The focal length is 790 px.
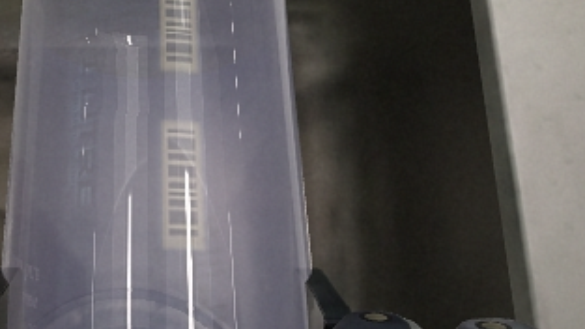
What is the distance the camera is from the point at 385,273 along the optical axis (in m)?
0.34

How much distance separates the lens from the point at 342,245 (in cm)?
36.0

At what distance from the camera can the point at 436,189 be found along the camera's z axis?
0.30m

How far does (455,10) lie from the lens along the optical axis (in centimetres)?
28.1
